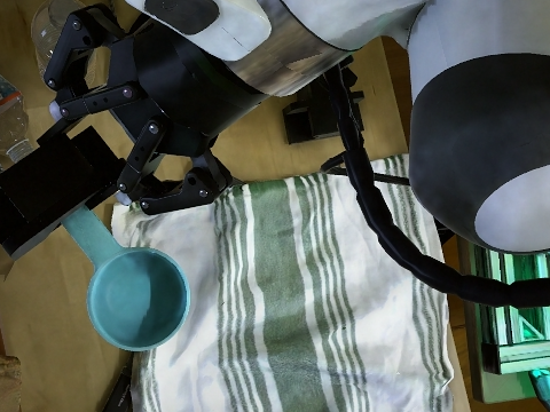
Operator: Which is the more distant of the point at column 214, row 183 and the point at column 348, row 227?
a. the point at column 348, row 227
b. the point at column 214, row 183
Robot: a
Operator: What's the 3D distance the point at column 253, row 102 to the point at column 214, row 183?
a. 1.8 centimeters
b. 3.5 centimeters
c. 6.8 centimeters
d. 1.0 centimeters
Robot: c
Operator: The point at column 144, row 211 is how far from the camera?
a. 23.9 centimeters
b. 45.4 centimeters
Robot: b
Operator: I'm trying to figure out if the point at column 253, row 102 or the point at column 38, row 258 is closer to the camera. Which?
a. the point at column 38, row 258
b. the point at column 253, row 102
Robot: b
Operator: If you measured straight from the point at column 144, row 211 to the point at column 315, row 152 with a ruler, what would you get?
a. 47.9 centimeters
b. 93.3 centimeters
Robot: a
Operator: Is the gap between the camera and the point at column 340, row 231 smaller than 70 centimeters?
a. No
b. Yes
Robot: a
